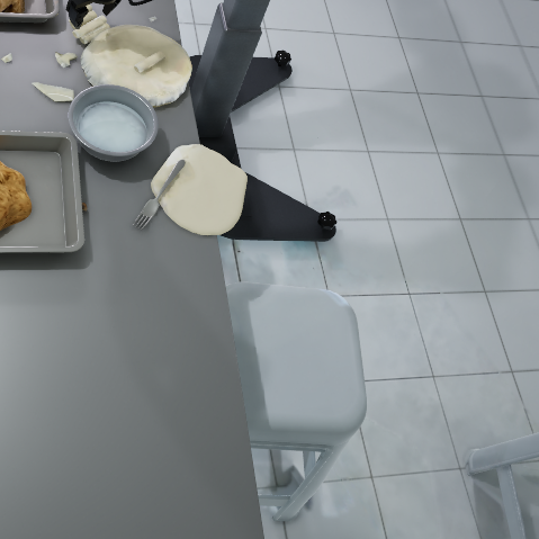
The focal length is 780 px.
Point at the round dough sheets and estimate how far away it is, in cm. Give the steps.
Location: (174, 66)
Edges: (98, 43), (188, 79)
Size in pixels = √((188 − 98)² + (79 − 43)²) = 97 px
Real size ≈ 21.6 cm
Depth = focal length × real size ÷ size in pixels = 780 × 21.6 ÷ 97 = 173.7 cm
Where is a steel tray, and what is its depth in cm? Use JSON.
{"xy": [32, 11], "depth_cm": 179.4}
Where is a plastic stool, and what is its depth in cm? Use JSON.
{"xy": [517, 451], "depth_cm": 224.7}
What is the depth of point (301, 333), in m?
1.774
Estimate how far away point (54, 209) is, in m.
1.560
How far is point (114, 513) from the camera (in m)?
1.311
